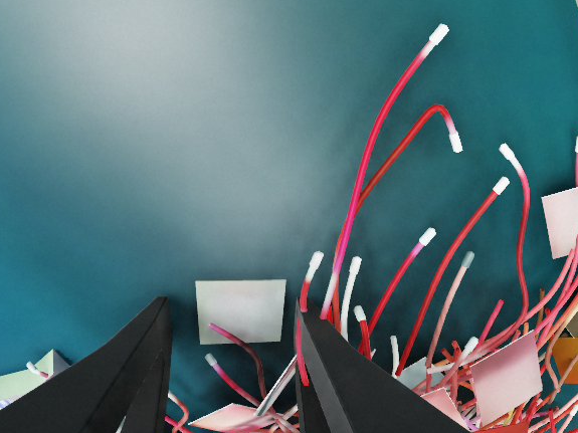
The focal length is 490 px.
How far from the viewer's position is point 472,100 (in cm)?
10.1

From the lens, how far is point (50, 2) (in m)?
0.08

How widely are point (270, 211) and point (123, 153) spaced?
0.04 metres

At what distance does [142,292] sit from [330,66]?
0.07 metres

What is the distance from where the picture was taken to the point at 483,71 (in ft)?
0.32

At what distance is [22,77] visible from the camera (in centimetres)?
9.0

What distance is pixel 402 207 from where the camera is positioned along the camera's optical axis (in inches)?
4.47

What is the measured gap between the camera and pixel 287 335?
0.13 meters

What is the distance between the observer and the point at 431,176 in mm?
110

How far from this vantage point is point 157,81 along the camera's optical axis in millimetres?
94

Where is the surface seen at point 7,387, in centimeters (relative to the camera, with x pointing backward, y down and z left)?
(-13.2, 5.5, 9.1)

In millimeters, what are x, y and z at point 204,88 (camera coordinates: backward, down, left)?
(-96, -26, 17)

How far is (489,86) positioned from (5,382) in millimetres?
164

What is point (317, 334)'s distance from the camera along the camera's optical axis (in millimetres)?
99

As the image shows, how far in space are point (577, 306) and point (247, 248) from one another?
0.09 m

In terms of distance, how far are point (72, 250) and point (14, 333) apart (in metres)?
0.04

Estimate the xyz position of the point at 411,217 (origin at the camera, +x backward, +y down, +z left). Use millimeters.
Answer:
(-115, 0, -30)

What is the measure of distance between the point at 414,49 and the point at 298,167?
1.41 inches
